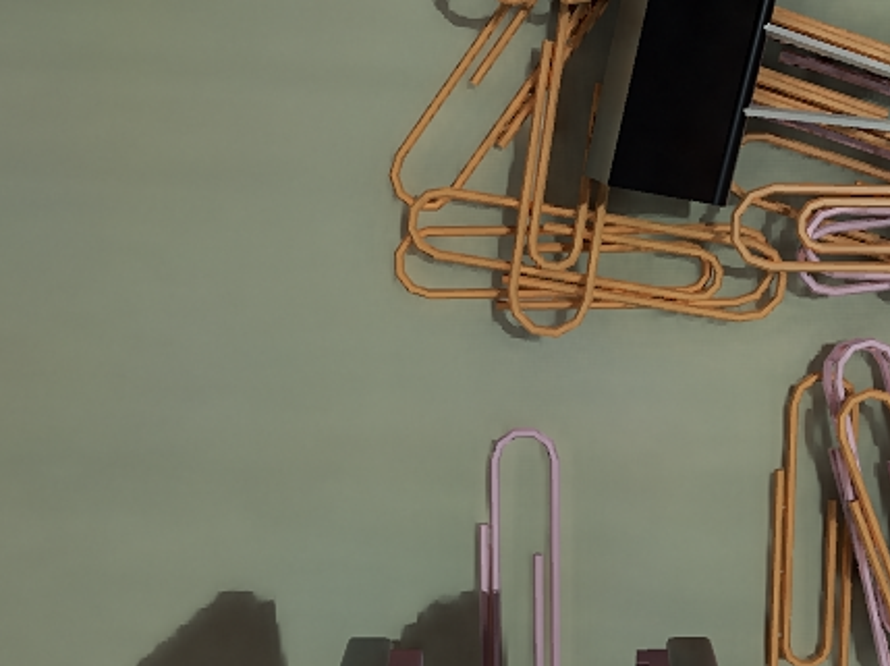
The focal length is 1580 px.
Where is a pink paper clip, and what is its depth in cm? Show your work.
Location: (490, 534)
Endpoints: (479, 601), (560, 601)
Size in pixels = 560 - 479 = 81 px
Actual size ~ 1.0 cm
Depth = focal length * actual size / size in pixels = 1580 * 1.0 / 81 = 19.5 cm
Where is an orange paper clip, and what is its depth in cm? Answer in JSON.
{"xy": [822, 654], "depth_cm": 20.7}
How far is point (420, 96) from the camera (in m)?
0.193
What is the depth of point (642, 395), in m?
0.201
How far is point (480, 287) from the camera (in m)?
0.198
